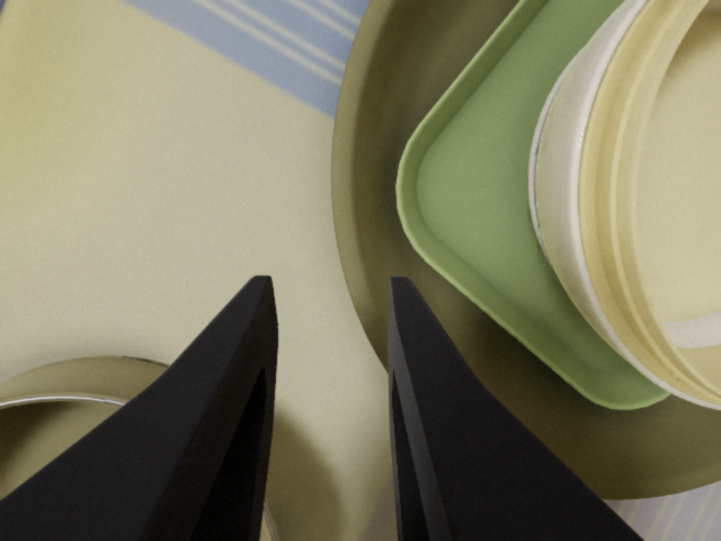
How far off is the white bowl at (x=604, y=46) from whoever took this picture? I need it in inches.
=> approx. 5.4 inches
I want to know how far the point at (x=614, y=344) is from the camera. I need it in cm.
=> approx. 14.9 centimetres
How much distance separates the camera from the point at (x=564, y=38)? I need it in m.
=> approx. 0.201 metres
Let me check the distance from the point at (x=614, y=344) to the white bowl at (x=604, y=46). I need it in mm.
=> approx. 70 millimetres
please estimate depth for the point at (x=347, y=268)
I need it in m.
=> approx. 0.170 metres
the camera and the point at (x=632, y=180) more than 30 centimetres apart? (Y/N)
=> N
